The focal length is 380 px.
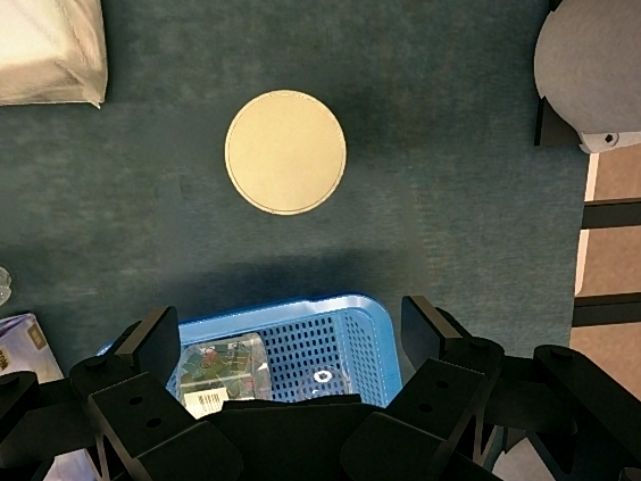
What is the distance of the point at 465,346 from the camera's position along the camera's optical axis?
0.342 ft

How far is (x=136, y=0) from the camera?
1.129 ft

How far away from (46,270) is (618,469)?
18.62 inches

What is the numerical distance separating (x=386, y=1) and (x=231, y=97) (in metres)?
0.171

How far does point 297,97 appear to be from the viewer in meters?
0.211

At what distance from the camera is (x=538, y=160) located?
1.357 feet

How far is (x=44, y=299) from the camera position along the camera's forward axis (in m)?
0.401

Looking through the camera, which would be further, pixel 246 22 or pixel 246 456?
pixel 246 22

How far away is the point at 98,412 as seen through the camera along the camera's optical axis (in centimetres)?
7.3

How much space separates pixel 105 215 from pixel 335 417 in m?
0.387

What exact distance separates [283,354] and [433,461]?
396 millimetres

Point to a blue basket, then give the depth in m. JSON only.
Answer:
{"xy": [391, 378], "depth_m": 0.344}

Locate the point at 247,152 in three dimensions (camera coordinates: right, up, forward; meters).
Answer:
(-0.042, 0.049, 0.216)

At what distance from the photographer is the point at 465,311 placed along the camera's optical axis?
0.448 m

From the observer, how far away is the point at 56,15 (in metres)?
0.310

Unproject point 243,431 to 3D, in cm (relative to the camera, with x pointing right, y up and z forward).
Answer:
(-1.5, -3.8, 7.4)

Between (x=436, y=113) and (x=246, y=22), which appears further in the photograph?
(x=436, y=113)

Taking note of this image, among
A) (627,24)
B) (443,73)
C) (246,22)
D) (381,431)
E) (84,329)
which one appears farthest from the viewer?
(84,329)
